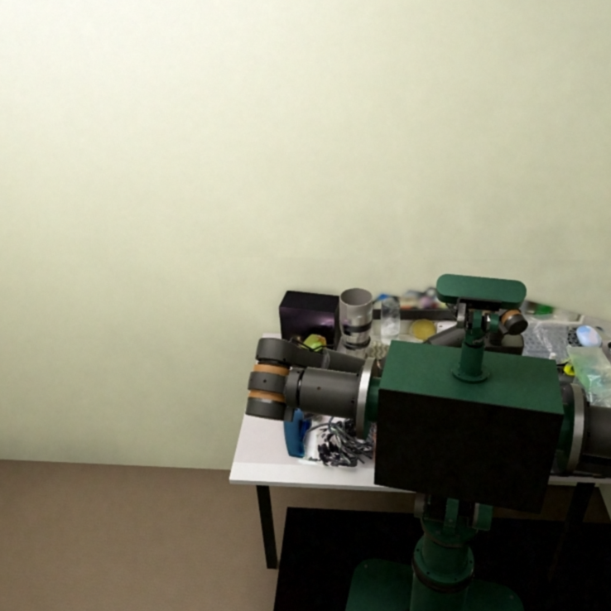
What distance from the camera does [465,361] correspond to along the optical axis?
3.727 feet

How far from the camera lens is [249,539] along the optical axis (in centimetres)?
230.3

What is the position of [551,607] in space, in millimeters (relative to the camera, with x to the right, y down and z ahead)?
(809, 993, 2044)

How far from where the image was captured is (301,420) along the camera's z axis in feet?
5.778

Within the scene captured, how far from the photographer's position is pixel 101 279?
6.818 ft

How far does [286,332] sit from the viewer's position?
6.617 ft

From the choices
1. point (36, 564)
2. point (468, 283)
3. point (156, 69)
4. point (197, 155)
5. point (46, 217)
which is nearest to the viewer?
point (468, 283)

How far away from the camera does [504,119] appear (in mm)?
1664

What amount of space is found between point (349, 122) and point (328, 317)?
590 mm

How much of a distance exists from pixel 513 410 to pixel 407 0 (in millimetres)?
1034

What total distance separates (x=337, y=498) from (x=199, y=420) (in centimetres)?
62.3

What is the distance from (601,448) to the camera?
3.674 ft

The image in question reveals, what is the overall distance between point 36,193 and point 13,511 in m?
1.327

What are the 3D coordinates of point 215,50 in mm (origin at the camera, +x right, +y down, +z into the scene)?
(-236, -670, 1624)

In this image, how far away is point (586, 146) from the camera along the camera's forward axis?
1686 millimetres

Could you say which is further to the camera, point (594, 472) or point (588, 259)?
point (588, 259)

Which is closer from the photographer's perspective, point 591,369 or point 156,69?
point 156,69
